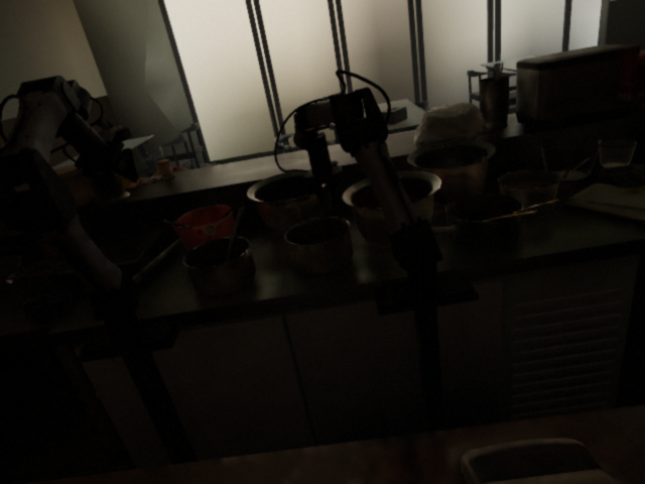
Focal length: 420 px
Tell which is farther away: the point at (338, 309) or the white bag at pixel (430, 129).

The white bag at pixel (430, 129)

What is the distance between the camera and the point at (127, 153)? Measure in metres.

~0.957 metres

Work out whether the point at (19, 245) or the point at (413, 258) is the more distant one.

The point at (19, 245)

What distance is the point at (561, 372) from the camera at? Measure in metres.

~1.192 metres

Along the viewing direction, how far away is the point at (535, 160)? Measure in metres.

~1.496 metres

